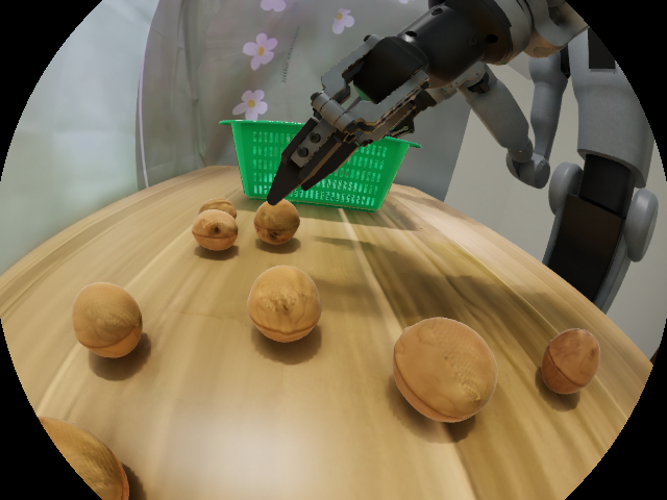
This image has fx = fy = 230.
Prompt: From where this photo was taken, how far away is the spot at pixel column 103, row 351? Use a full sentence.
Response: The distance between the lens and the spot at pixel column 103, row 351 is 5.1 cm.

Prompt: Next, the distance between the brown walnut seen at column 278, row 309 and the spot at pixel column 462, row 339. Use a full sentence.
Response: A string stretched from the brown walnut seen at column 278, row 309 to the spot at pixel column 462, row 339 would measure 6.4 cm.

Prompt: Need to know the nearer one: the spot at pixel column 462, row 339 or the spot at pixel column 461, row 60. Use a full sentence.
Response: Comparing how far the spot at pixel column 462, row 339 and the spot at pixel column 461, row 60 are from the camera, the nearer is the spot at pixel column 462, row 339.

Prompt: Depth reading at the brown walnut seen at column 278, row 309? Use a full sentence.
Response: From where the picture was taken, the brown walnut seen at column 278, row 309 is about 8.2 cm away.

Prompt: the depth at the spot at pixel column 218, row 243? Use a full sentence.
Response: In camera coordinates, the spot at pixel column 218, row 243 has a depth of 14.8 cm.

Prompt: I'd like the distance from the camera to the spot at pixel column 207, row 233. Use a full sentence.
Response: The scene depth at the spot at pixel column 207, row 233 is 14.3 cm.

